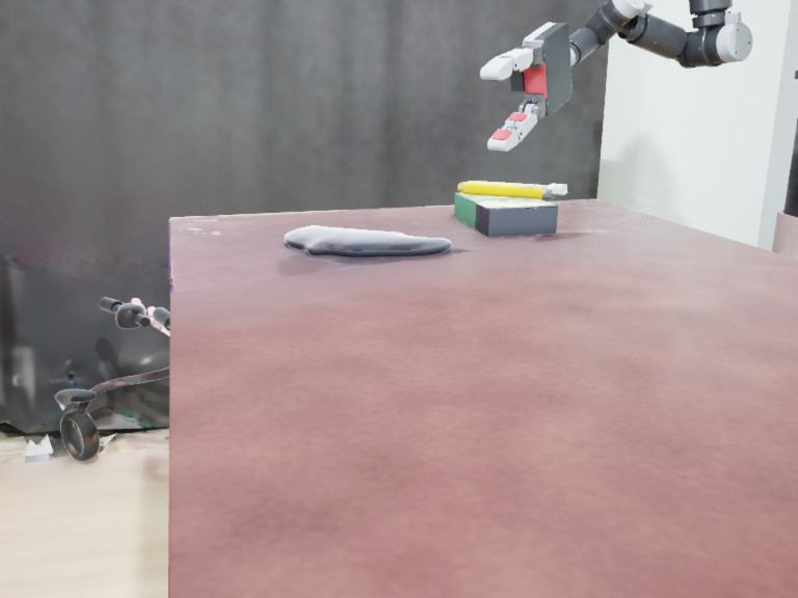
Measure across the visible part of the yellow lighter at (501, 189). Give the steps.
Physical span ≈ 9.9 cm
Edges: (458, 188), (567, 192)
Span in pixels = √((567 - 458)² + (192 - 188)²) = 109 px
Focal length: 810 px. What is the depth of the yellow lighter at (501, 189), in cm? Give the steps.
Depth = focal length × physical span / span in pixels = 810 × 9.9 / 109 = 73.6 cm
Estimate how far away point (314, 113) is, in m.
2.364
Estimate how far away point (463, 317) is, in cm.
45.1
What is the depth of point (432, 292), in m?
0.502
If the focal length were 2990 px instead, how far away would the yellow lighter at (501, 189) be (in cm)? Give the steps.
Depth = focal length × physical span / span in pixels = 2990 × 9.9 / 109 = 271.6 cm
